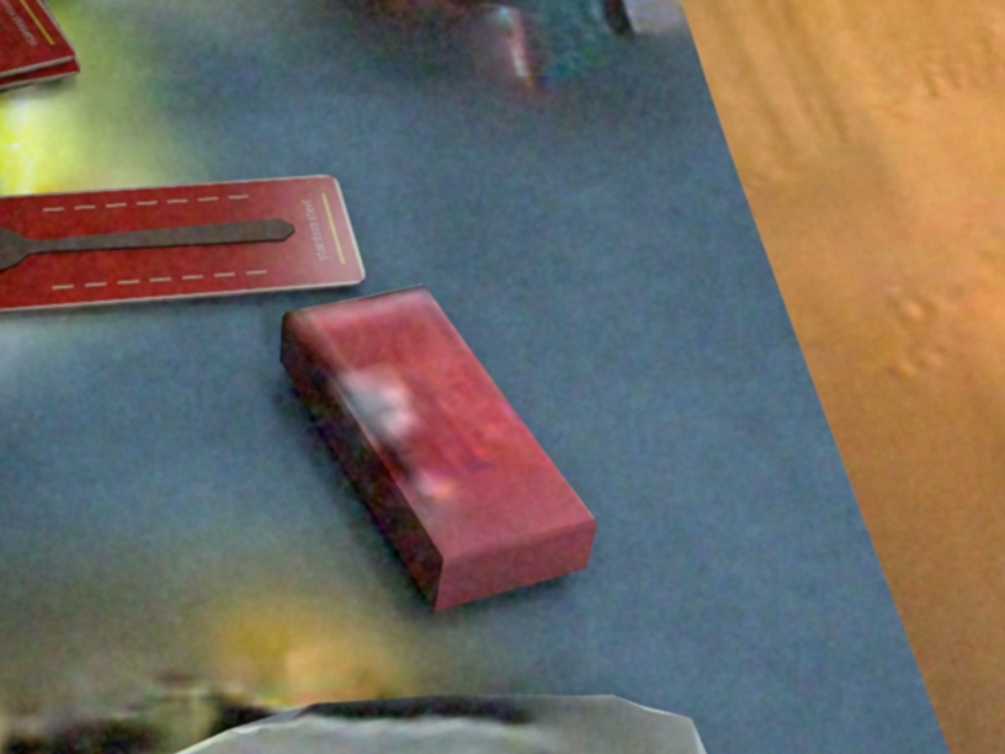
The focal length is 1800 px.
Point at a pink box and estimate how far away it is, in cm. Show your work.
Position in the image: (458, 477)
Endpoints: (358, 488), (504, 397)
Apparent size = sqrt((504 - 358)**2 + (488 - 397)**2) = 172 px
Physical size ~ 3.8 cm
Depth = focal length * physical size / apparent size = 1800 * 3.8 / 172 = 39.8 cm
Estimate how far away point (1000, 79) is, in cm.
86.9
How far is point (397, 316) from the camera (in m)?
0.417
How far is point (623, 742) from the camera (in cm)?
32.4
